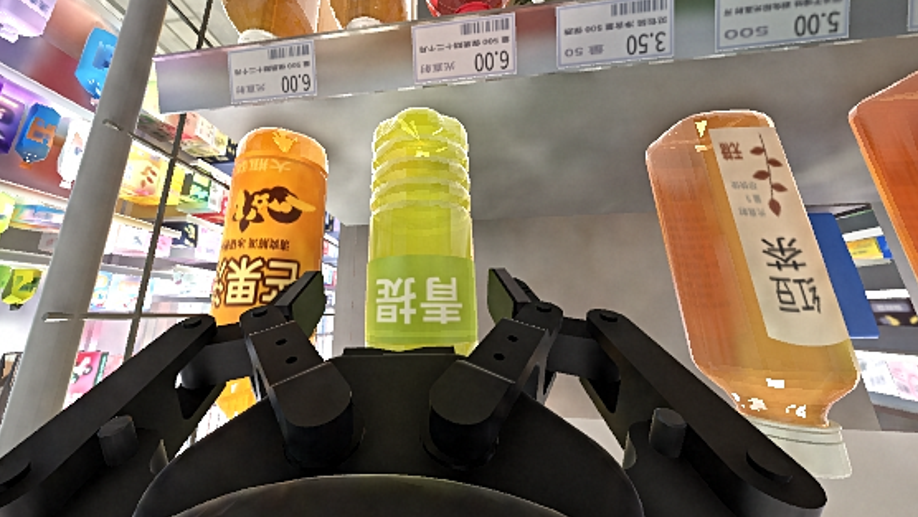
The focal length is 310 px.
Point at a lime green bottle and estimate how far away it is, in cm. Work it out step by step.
Pixel: (420, 159)
Edges: (369, 232), (471, 232)
Size in pixels = 471 - 369 = 102 px
Actual size ≈ 5.8 cm
Distance = focal length × actual size / size in pixels = 310 × 5.8 / 102 = 17.6 cm
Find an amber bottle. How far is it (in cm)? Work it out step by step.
Pixel: (785, 317)
Edges: (691, 115), (797, 424)
Size in pixels = √((797 - 691)² + (424 - 115)²) = 327 px
Actual size ≈ 17.1 cm
Distance = focal length × actual size / size in pixels = 310 × 17.1 / 327 = 16.2 cm
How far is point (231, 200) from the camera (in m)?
0.19
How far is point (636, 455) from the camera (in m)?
0.06
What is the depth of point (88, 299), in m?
0.14
